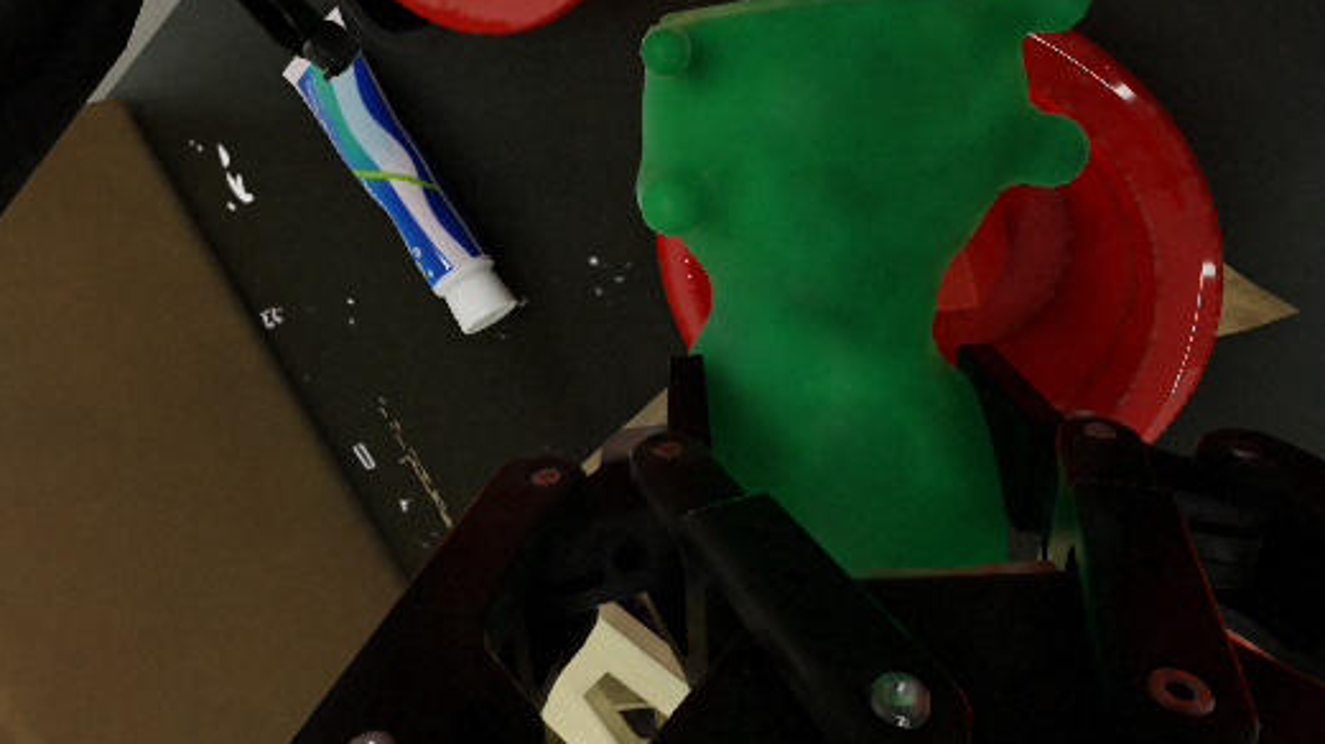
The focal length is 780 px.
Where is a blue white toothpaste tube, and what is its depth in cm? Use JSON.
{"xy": [436, 233], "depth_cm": 38.2}
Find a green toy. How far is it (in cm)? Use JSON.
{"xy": [803, 121], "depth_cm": 10.2}
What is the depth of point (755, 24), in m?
0.104
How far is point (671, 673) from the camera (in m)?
0.244
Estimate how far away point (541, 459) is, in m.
0.120
